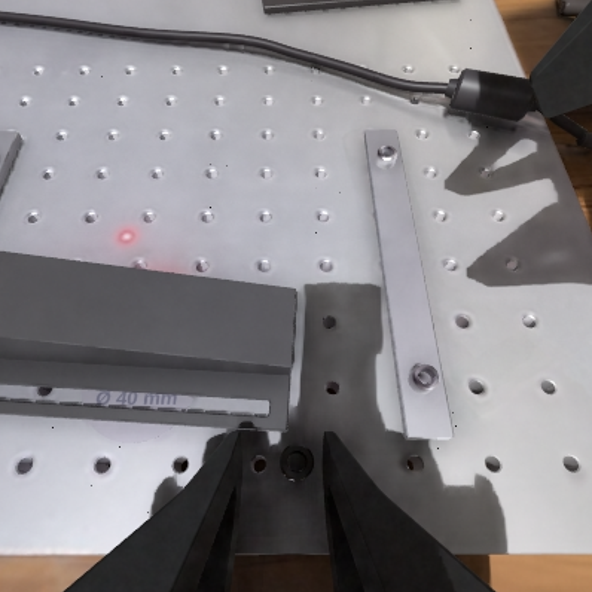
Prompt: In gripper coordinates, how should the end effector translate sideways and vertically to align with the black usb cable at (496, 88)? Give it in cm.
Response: 9.7 centimeters right, 10.3 centimeters up.

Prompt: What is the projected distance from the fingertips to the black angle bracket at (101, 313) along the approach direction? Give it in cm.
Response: 2.3 centimeters.

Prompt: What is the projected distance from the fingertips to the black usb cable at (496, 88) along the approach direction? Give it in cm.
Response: 11.6 centimeters.

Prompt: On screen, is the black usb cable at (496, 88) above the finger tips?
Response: Yes.

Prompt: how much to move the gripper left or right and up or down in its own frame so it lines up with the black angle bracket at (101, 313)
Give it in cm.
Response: 5.7 centimeters left, 3.4 centimeters up.

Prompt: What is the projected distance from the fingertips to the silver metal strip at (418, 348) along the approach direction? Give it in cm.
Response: 2.9 centimeters.

